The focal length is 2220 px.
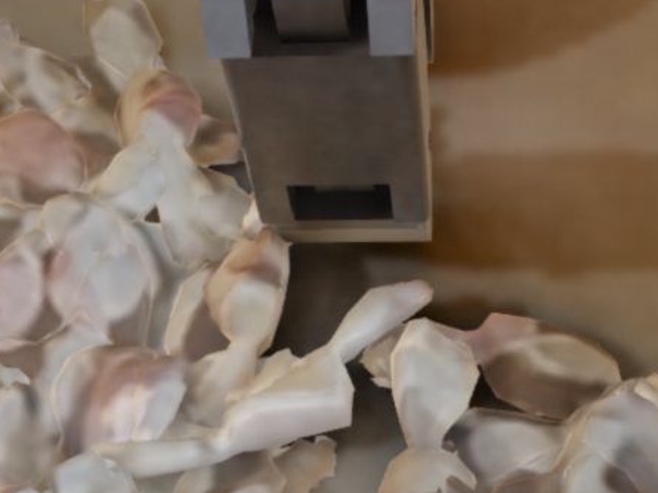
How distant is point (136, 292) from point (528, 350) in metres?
0.09

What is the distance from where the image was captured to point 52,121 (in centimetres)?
52.8

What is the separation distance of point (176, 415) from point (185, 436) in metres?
0.01

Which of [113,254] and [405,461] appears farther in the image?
[113,254]

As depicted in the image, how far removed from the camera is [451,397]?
476 millimetres

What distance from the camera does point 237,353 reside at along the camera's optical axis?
1.612ft

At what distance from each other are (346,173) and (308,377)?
0.211 feet

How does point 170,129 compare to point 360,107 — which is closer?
point 360,107

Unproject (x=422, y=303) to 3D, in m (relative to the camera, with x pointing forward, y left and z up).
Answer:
(0.484, -0.020, -0.012)

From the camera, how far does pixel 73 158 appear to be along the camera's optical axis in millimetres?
522

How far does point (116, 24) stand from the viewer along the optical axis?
0.54 m

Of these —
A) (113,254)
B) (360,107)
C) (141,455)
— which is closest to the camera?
(360,107)

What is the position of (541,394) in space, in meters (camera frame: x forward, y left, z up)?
(0.483, -0.046, -0.032)

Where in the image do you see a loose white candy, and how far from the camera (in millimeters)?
(312, 397), 476 millimeters

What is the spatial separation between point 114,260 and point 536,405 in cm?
10.1

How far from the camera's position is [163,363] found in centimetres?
48.6

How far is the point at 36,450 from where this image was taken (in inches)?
18.78

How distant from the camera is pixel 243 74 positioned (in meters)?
0.40
